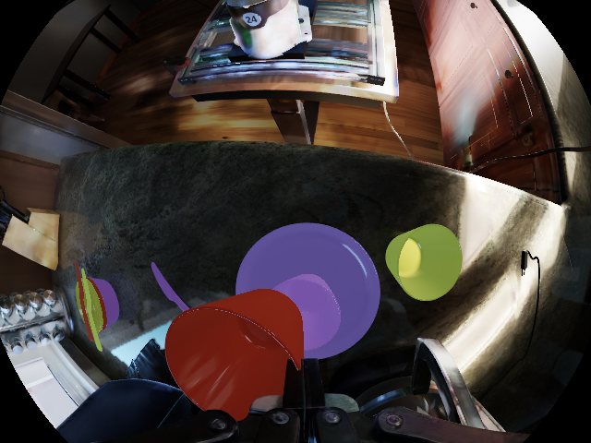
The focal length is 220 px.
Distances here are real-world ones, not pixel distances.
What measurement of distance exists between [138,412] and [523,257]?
0.70 m

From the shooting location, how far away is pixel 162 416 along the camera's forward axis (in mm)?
210

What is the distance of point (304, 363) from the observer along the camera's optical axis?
85mm

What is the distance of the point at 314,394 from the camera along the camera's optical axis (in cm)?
6.2

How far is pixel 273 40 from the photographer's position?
0.33 metres

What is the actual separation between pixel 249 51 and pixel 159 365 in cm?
68.1

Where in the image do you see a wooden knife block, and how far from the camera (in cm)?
[51, 231], 36.1 cm

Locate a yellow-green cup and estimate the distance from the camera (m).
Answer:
[427, 259], 0.245 m

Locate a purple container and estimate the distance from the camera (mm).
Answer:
(114, 302), 316 mm

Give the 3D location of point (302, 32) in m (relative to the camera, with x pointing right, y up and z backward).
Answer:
(0.015, 0.422, -0.361)

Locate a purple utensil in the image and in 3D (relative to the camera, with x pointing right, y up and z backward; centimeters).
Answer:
[162, 281], at (-22.5, -10.2, -31.4)

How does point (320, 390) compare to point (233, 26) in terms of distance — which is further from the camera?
point (233, 26)

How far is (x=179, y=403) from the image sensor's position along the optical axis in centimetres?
25.9

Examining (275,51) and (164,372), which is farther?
(275,51)

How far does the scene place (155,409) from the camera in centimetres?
21.7

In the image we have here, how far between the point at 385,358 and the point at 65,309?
84.6 cm

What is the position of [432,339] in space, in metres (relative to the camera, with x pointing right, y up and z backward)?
(0.159, -0.136, -0.193)

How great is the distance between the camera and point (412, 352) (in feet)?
0.79

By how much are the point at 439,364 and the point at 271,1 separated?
1.817 feet

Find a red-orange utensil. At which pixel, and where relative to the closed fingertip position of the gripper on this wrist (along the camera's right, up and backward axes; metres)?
[82, 304], offset (-0.442, -0.095, -0.184)

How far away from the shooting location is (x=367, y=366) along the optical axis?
245 millimetres

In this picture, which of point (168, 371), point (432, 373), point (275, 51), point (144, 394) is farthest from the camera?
point (275, 51)
